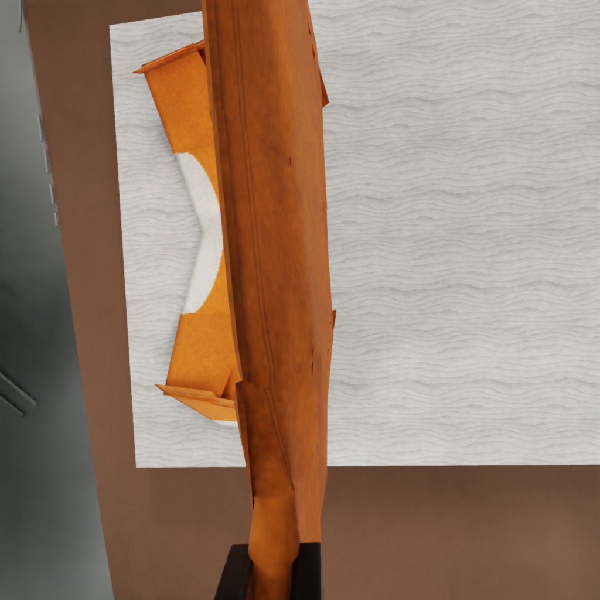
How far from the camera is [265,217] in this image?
0.196 metres

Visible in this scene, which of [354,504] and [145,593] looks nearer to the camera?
[354,504]

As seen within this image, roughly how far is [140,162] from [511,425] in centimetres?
40.2

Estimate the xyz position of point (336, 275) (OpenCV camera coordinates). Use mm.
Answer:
(32, -22, 511)

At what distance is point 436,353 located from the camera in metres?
0.497

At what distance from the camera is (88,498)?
1.454 meters

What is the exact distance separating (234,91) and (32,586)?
5.450 feet

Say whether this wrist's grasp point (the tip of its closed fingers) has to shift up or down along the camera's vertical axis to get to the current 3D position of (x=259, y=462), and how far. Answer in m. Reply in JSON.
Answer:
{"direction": "up", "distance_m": 0.030}

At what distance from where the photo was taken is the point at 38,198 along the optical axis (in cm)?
146.7

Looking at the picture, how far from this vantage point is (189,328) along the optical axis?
0.519 meters

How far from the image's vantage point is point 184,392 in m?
0.477

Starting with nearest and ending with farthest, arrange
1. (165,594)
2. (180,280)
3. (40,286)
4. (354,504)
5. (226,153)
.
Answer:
1. (226,153)
2. (180,280)
3. (354,504)
4. (165,594)
5. (40,286)

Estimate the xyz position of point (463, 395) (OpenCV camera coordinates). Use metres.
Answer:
(0.138, 0.081, 0.493)

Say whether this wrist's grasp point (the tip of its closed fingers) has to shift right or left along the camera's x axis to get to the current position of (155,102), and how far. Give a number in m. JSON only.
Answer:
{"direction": "left", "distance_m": 0.118}

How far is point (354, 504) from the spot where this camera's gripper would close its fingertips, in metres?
0.485

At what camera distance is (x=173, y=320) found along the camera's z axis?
21.24 inches

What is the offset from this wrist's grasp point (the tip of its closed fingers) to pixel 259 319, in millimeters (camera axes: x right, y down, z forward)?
(-6, -67, 28)

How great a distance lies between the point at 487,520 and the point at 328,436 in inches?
8.03

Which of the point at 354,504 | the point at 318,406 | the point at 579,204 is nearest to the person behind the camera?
the point at 318,406

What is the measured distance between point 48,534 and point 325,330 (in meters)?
1.473

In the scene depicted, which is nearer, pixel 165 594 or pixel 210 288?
pixel 210 288

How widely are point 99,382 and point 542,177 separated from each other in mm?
501

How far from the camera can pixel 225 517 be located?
0.636m

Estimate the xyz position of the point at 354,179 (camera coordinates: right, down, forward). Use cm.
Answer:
(4.7, -10.5, 50.7)

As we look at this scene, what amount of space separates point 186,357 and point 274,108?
1.055 ft

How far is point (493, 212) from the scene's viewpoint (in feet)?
1.597

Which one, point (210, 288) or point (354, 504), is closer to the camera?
point (210, 288)
